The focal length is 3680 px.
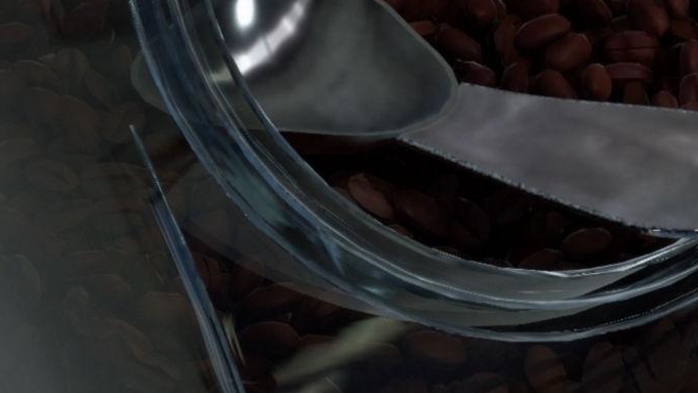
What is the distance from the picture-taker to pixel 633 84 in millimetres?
609

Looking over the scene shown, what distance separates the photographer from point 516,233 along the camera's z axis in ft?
1.958

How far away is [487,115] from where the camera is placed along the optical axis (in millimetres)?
582

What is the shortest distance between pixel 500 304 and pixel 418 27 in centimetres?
9.7

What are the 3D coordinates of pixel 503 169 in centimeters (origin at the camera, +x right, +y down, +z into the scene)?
(2.4, -0.4, 56.8)

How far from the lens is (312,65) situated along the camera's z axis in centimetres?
61.7

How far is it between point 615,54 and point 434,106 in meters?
0.038

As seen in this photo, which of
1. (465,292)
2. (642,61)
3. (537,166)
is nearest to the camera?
(465,292)

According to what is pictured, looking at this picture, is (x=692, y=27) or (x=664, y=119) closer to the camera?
(x=664, y=119)

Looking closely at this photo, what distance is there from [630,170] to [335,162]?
6.1 centimetres

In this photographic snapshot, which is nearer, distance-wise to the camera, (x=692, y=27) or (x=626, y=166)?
(x=626, y=166)

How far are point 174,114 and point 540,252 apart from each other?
8.3 centimetres

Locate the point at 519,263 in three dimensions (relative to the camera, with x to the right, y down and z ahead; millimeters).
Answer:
(27, 11, 585)

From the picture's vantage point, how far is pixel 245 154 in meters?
0.521

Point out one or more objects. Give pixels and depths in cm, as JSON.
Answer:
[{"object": "metal scoop", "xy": [343, 63], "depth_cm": 61.5}]

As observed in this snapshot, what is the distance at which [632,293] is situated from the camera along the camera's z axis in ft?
1.770

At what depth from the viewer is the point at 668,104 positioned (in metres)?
0.604

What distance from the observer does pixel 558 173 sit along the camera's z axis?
56.4 centimetres
